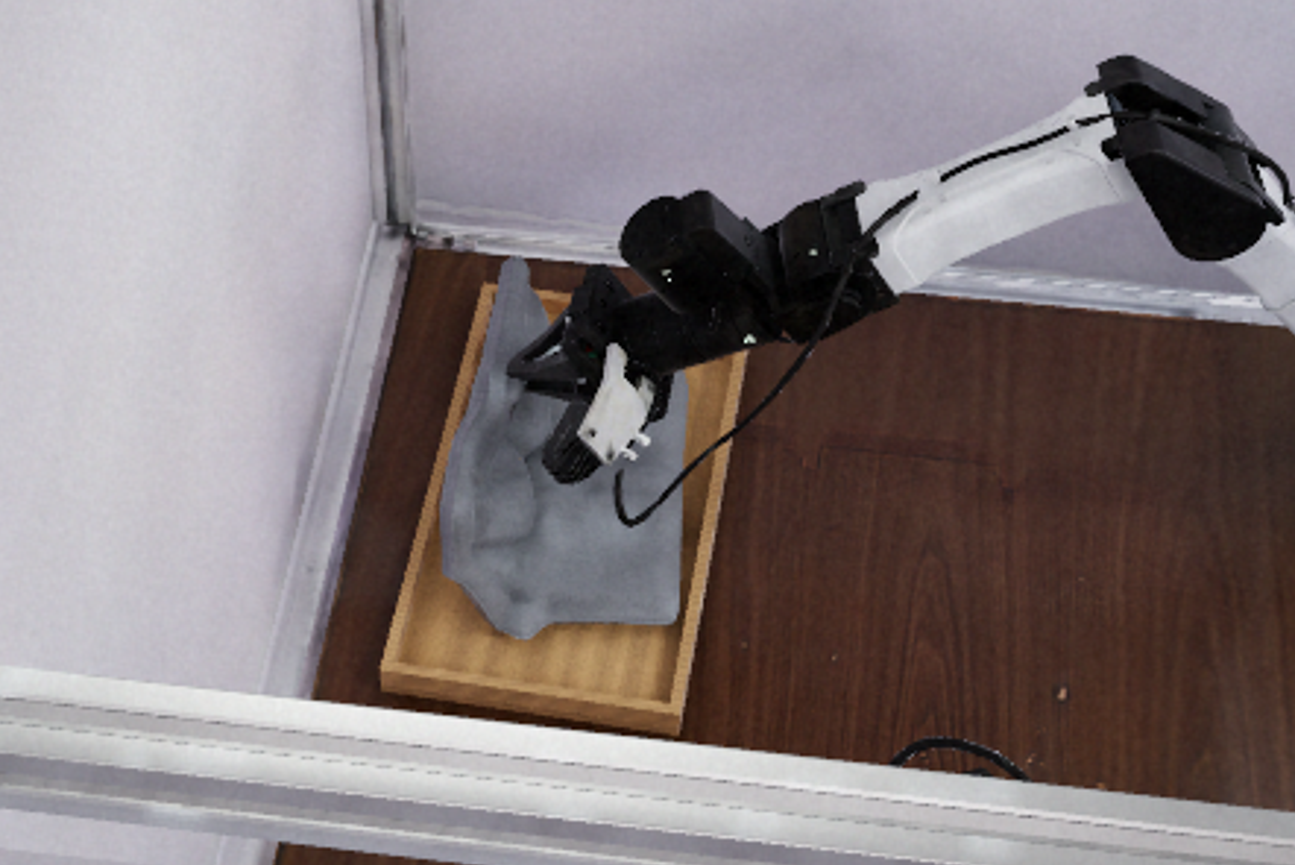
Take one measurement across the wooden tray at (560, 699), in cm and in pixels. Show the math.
True span ≈ 20.2 cm
Edge pixels: (390, 673), (679, 717)
Span in the image = sqrt((679 - 390)^2 + (717 - 673)^2) = 292 px
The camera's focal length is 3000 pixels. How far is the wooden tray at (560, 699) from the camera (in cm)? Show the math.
Depth = focal length * true span / span in the image = 3000 * 20.2 / 292 = 207.5 cm
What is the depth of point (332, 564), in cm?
218.7
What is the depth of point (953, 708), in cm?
207.7
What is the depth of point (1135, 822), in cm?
81.6
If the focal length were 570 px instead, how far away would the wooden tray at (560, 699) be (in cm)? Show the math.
Depth = focal length * true span / span in the image = 570 * 20.2 / 292 = 39.4 cm
